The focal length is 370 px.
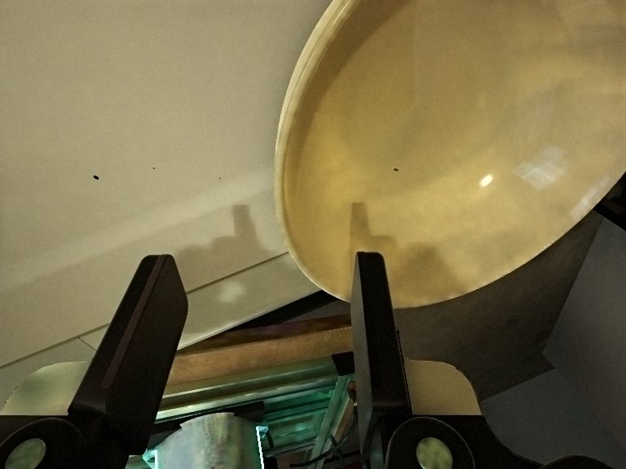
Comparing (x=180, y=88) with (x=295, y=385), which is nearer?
(x=180, y=88)

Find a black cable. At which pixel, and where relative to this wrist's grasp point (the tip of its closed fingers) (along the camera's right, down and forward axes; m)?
(345,438), offset (0.065, 0.325, 0.510)

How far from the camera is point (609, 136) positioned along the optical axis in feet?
0.476

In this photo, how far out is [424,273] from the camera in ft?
0.561

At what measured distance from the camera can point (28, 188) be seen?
5.29 inches

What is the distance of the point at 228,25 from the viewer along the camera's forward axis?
0.397ft

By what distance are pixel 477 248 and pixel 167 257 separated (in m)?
0.144

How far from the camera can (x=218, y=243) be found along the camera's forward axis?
17.4 centimetres

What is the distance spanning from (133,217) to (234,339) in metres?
0.422

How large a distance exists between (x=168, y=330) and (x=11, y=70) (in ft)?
0.313

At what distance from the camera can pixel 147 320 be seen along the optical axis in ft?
0.246

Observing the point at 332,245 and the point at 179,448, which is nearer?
the point at 332,245

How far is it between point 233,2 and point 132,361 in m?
0.110

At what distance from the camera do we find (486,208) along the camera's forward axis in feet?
0.585

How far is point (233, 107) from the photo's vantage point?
0.138 metres

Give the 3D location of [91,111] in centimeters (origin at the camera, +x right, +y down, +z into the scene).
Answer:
(-7.5, -4.2, 12.5)

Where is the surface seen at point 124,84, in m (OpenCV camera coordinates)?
(-0.063, -0.050, 0.123)

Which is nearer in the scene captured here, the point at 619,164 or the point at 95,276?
the point at 619,164
